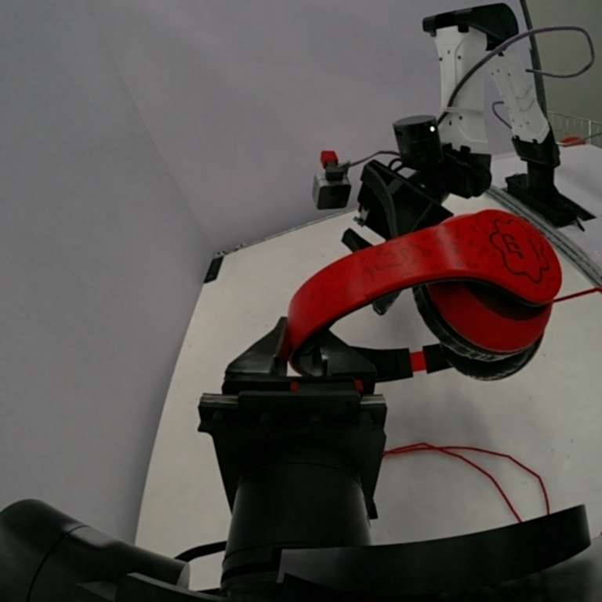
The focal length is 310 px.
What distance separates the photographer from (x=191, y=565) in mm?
242

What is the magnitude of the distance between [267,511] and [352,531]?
0.030m

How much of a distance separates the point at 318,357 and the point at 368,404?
5.0 cm

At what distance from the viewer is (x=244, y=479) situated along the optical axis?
4.40 inches

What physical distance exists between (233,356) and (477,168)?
46.6 centimetres

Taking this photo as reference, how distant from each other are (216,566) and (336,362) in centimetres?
29.6

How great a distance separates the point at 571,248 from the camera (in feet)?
1.287

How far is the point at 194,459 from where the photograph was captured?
1.178 feet

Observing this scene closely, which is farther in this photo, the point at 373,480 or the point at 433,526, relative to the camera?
the point at 433,526

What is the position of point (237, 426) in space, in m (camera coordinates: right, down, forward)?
(-0.027, 0.053, 0.120)

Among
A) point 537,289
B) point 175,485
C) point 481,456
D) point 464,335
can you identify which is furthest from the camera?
point 175,485

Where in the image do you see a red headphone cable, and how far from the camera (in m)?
(433, 447), 0.268 m

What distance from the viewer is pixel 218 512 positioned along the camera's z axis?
0.957ft

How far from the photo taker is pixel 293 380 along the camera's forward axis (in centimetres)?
13.1

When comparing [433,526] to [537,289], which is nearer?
[537,289]

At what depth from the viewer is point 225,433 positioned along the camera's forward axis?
0.117 meters

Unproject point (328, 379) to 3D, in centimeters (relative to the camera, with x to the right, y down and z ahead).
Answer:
(1.2, 3.4, 13.1)

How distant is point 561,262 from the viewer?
0.372 metres
